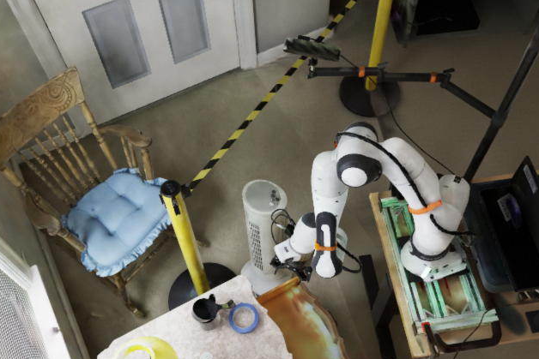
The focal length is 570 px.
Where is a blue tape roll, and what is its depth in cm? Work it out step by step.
Location: (245, 331)
Endpoints: (244, 303), (244, 334)
Apparent size = 334 - 303 = 31 px
Real size ≈ 11.1 cm
Distance from the camera = focal length · real size / apparent size = 570 · 11.1 / 31 = 204.1 cm
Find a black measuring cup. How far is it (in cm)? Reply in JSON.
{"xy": [199, 309], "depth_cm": 200.9}
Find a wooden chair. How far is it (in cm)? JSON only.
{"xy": [1, 142], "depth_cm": 216.1}
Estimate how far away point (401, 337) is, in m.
2.594
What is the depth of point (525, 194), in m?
1.802
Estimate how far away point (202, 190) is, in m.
3.007
